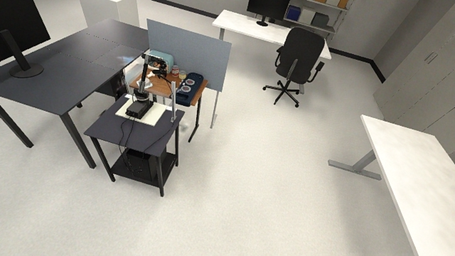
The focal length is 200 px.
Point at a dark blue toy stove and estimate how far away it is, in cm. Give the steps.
Location: (188, 87)
Opposite edges: (179, 84), (196, 93)
Apparent size = √((196 − 179)² + (93 − 84)²) = 19 px
Physical size ≈ 17.8 cm
Depth = focal length × physical size / apparent size = 200 × 17.8 / 19 = 187.4 cm
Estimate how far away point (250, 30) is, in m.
2.960
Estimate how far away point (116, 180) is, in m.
1.809
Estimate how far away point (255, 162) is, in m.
2.245
